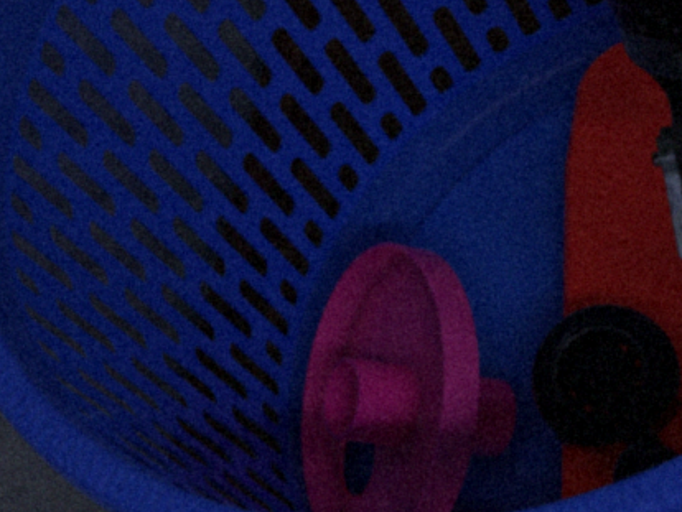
- Work out how far the blue basket at pixel column 470, row 145 is from the camera's viewpoint.
A. 3.1 m B. 6.5 m C. 0.7 m D. 1.5 m
- D. 1.5 m
- What is the true 3D distance from the black toy motorcycle at pixel column 653, row 404 to the blue basket at pixel column 470, row 145?
A. 0.7 m B. 0.4 m C. 0.2 m D. 1.3 m
- C. 0.2 m
- Say the depth of the black toy motorcycle at pixel column 653, row 404.
A. 1.3 m B. 0.8 m C. 0.4 m
- A. 1.3 m
- Range to the point at column 109, row 163?
A. 1.5 m B. 3.7 m C. 2.3 m
- A. 1.5 m
- Say the depth of the point at column 478, row 486.
A. 2.9 m B. 6.1 m C. 1.4 m D. 12.9 m
- C. 1.4 m
- Tell me the distance from the camera to the point at column 519, row 435.
A. 1.4 m B. 2.3 m
- A. 1.4 m
- How far back from the lens is the point at column 529, row 470?
A. 1.4 m B. 0.4 m C. 0.8 m D. 2.6 m
- A. 1.4 m
